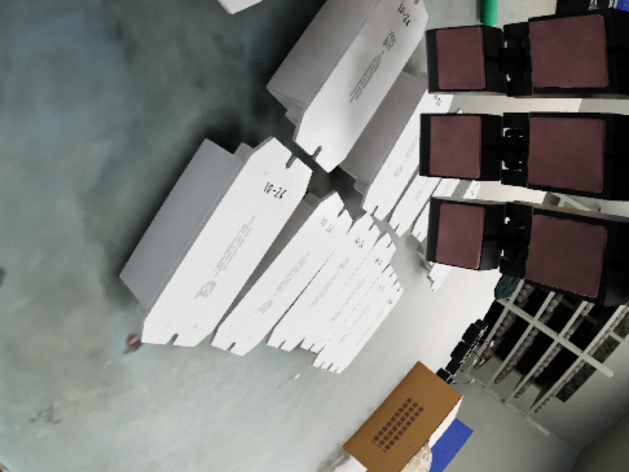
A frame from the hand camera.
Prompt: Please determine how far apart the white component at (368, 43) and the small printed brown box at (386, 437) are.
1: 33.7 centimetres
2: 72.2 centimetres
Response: 2

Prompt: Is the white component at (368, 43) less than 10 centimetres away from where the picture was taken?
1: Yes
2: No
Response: 2

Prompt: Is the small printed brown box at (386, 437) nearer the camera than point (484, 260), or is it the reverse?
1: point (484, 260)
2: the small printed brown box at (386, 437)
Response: 1

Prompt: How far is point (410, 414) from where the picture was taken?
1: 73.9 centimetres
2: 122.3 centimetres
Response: 1

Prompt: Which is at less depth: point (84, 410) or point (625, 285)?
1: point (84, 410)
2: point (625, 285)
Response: 2

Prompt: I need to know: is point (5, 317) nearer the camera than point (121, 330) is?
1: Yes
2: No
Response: 1

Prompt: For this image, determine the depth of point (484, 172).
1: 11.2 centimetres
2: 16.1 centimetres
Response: 2

